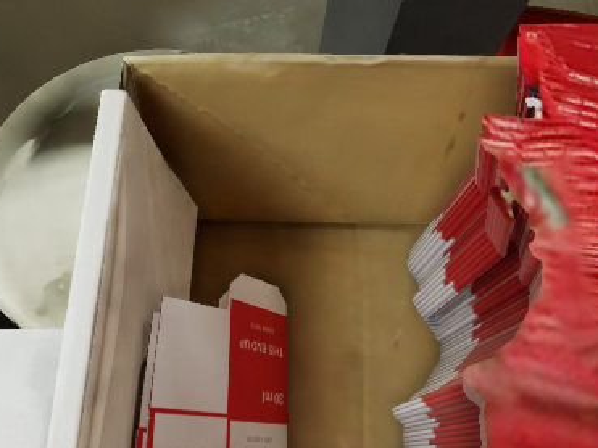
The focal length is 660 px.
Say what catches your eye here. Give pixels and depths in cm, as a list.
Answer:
- flat box (223, 374): 32.4 cm

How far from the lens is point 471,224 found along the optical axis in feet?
0.995

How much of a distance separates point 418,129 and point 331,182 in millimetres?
63

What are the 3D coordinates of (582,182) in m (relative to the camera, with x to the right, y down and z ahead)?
(0.103, -0.015, 0.238)

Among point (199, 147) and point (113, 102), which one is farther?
point (199, 147)

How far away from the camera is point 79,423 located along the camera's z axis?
222 mm

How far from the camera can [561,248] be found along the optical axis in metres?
0.229

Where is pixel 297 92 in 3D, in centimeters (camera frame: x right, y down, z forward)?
(-0.1, -6.0, 29.9)

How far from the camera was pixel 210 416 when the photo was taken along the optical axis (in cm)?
31.1

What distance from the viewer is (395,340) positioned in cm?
38.6

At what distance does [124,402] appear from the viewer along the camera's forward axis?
26.6cm

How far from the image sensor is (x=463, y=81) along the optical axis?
0.293 m

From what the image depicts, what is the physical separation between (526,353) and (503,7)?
0.481 m

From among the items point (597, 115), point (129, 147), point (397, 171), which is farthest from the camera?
point (397, 171)

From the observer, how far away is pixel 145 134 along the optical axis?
291 millimetres

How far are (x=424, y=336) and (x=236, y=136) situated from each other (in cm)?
16.3

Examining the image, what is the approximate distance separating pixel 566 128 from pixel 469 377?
0.335ft

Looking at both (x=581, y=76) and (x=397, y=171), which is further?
(x=397, y=171)
